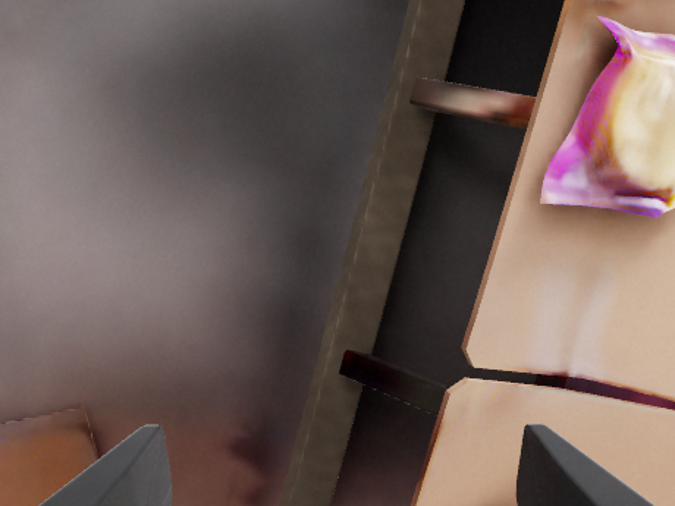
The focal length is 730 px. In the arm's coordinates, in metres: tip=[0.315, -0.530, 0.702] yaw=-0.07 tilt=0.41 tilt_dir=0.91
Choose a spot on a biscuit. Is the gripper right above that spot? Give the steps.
Biscuit: at (672, 123)
Going straight down, the gripper lands at: (190, 202)
Error right in the picture ≈ 0.127 m
Error up in the picture ≈ 0.054 m
Picture right, in the arm's axes = (cos(yaw), sin(yaw)) = (cos(-0.07), sin(-0.07)) = (0.998, -0.070)
Picture up, in the arm's axes = (-sin(yaw), cos(yaw)) = (0.070, 0.998)
Move = error right × picture right + error up × picture up = 0.127 × (0.998, -0.070) + 0.054 × (0.070, 0.998) = (0.131, 0.045) m
New position = tip + move = (0.315, -0.530) + (0.131, 0.045) = (0.446, -0.485) m
Length of the move = √(0.131² + 0.045²) = 0.139 m
Lined up (within 0.02 m)? 0.139 ≥ 0.02, so no
